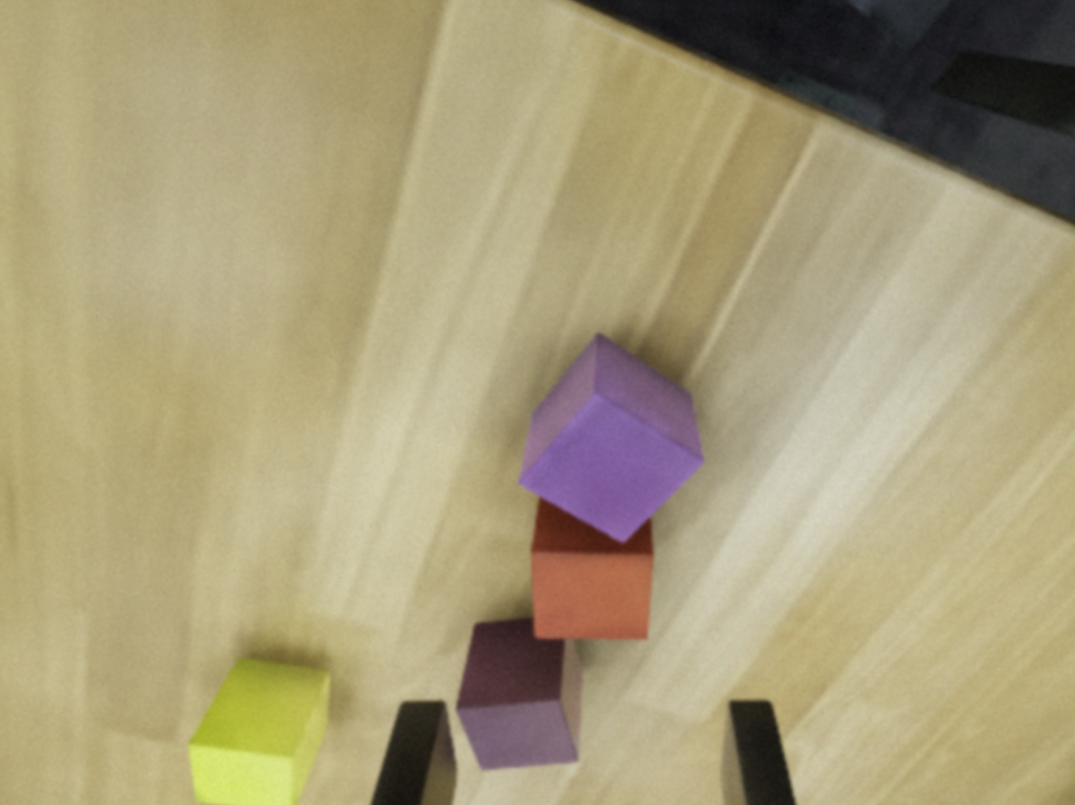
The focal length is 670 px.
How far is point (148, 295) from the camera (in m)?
0.135
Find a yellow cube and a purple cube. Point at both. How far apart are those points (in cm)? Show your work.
Yellow cube: pixel (270, 733), depth ≈ 17.3 cm
Purple cube: pixel (607, 455), depth ≈ 12.3 cm
Offset in the image plane ≈ 11.7 cm
Depth offset = 17.3 - 12.3 = 5.0 cm
Total distance = sqrt(offset in the image plane^2 + depth offset^2) = sqrt(11.7^2 + 5.0^2) = 12.7 cm
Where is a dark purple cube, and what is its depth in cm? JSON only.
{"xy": [507, 725], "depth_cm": 16.2}
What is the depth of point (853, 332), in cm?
13.9
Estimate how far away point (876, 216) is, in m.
0.127
